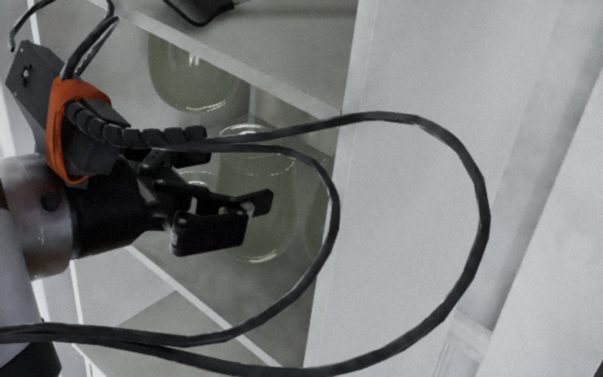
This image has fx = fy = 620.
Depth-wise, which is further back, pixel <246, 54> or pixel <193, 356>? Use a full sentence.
Comparing how far pixel <246, 54> and pixel <193, 356> are from the camera, the farther is pixel <246, 54>.

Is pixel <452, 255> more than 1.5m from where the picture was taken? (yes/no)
No

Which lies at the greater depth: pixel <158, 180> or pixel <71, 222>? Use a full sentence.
Between pixel <71, 222> and pixel <158, 180>, the one that lies farther from the camera is pixel <158, 180>.

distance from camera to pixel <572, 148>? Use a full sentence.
From the look of it, pixel <572, 148> is 0.587m from the camera.

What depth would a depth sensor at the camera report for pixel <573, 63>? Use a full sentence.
The estimated depth of pixel <573, 63> from the camera is 0.570m.

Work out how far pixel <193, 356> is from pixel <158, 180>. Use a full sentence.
The real-world distance between pixel <193, 356> and pixel <158, 180> is approximately 0.250m.

